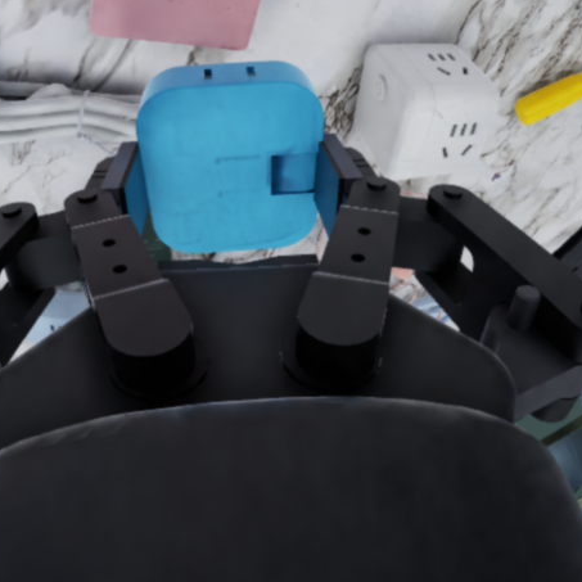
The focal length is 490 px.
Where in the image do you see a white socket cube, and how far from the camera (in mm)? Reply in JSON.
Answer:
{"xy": [402, 104], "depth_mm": 211}

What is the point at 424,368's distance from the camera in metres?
0.071

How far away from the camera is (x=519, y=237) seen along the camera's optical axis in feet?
0.323

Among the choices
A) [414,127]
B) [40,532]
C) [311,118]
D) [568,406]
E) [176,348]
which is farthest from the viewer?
[414,127]

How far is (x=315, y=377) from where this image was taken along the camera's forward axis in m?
0.068

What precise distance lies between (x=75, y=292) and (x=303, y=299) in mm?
326

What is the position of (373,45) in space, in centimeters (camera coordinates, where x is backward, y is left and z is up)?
(-23.2, -4.7, 12.7)

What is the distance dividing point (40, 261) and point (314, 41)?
18.6 centimetres

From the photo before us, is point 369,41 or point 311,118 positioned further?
point 369,41

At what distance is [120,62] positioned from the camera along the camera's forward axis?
8.13 inches

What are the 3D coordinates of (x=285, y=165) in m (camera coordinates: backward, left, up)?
(-0.147, 0.001, 0.039)

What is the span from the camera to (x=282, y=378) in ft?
0.228

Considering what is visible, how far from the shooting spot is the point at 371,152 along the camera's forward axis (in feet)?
0.841

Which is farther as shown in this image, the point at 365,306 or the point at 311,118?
the point at 311,118

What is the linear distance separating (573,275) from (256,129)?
0.309ft

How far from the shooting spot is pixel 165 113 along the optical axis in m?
0.127

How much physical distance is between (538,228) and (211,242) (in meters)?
0.408

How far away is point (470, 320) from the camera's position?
10.7 centimetres
